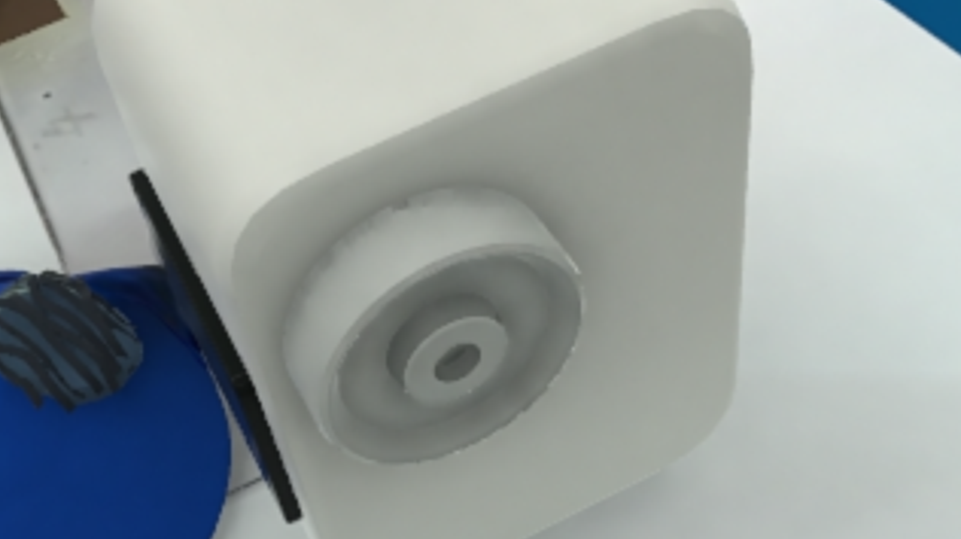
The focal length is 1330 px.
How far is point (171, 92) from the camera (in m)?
0.367
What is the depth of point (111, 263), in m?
0.646
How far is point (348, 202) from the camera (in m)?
0.338
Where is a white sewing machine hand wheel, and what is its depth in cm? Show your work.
Location: (396, 330)
Endpoints: (307, 408), (556, 242)
Apparent span = √((556 − 307)² + (408 − 242)²) = 299 px
Real span ≈ 7.8 cm
Depth = focal length × real span ÷ apparent span = 1330 × 7.8 ÷ 299 = 34.7 cm
